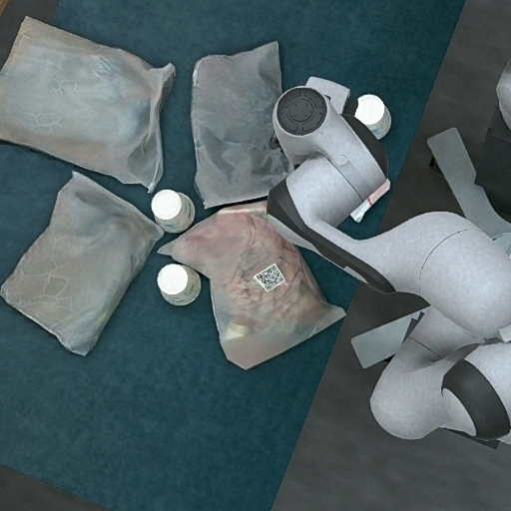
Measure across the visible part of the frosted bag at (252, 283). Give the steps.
Actual size ≈ 26.7 cm
Edge pixels: (209, 217), (293, 346)
Apparent size = √((293 − 209)² + (346 − 217)²) = 154 px
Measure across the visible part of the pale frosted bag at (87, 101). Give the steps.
Actual size ≈ 22.3 cm
Edge pixels: (68, 161), (107, 44)
Apparent size = √((107 − 68)² + (161 − 44)²) = 123 px
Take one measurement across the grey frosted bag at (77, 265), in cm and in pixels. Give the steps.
Actual size ≈ 26.6 cm
Edge pixels: (40, 325), (121, 197)
Apparent size = √((121 − 40)² + (325 − 197)²) = 151 px
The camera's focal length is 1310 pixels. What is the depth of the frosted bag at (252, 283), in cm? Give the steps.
Distance from the camera = focal length × actual size / apparent size = 1310 × 26.7 / 154 = 227.1 cm
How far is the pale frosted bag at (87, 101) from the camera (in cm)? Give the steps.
Distance from the camera = focal length × actual size / apparent size = 1310 × 22.3 / 123 = 237.5 cm
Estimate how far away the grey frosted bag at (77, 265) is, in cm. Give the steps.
Distance from the camera = focal length × actual size / apparent size = 1310 × 26.6 / 151 = 230.8 cm
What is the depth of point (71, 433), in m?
2.295
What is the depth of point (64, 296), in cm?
229.1
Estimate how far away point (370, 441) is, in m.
2.944
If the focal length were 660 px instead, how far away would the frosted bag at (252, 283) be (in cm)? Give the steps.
Distance from the camera = focal length × actual size / apparent size = 660 × 26.7 / 154 = 114.4 cm
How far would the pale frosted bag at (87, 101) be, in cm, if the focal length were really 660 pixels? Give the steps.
Distance from the camera = focal length × actual size / apparent size = 660 × 22.3 / 123 = 119.7 cm
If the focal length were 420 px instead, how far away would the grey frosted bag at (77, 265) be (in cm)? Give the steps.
Distance from the camera = focal length × actual size / apparent size = 420 × 26.6 / 151 = 74.0 cm
